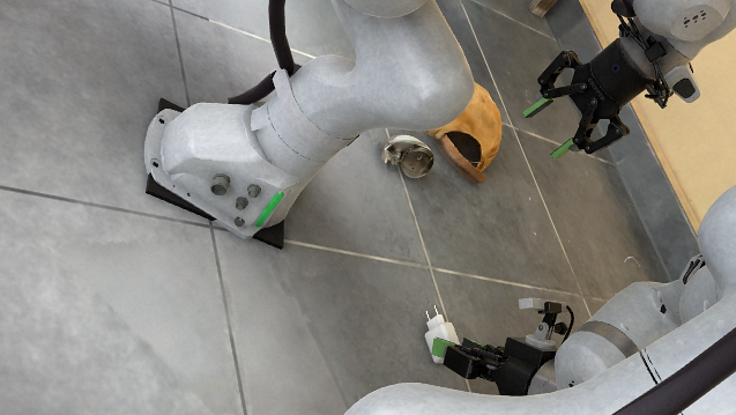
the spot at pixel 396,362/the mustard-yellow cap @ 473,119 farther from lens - The mustard-yellow cap @ 473,119.
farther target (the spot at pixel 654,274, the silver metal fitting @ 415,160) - The spot at pixel 654,274.
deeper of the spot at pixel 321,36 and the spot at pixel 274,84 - The spot at pixel 321,36.
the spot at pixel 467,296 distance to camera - 145 centimeters.
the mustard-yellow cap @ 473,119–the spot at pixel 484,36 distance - 49 centimeters.
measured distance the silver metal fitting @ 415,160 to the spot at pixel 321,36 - 29 centimeters.
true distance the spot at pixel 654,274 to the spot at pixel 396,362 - 89 centimeters.
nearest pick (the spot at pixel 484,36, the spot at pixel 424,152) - The spot at pixel 424,152.
